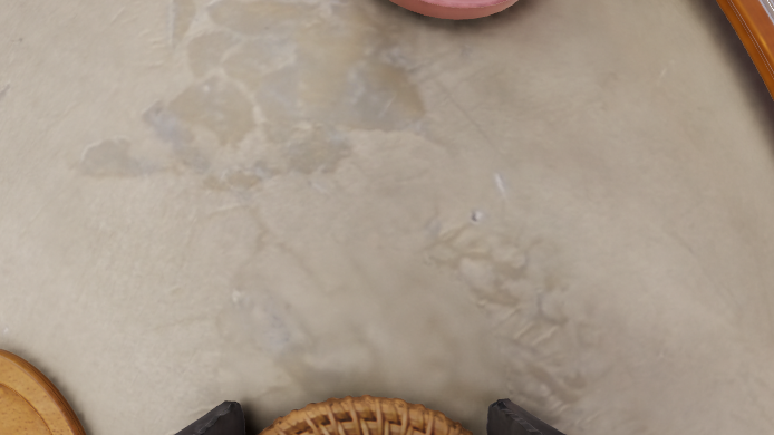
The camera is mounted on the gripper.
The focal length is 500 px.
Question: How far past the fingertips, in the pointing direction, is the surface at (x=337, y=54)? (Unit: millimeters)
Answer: About 76mm

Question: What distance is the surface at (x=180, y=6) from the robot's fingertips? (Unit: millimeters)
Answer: About 144mm

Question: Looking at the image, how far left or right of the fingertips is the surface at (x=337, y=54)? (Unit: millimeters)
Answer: 8mm left

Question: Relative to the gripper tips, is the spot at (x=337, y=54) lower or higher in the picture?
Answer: Higher

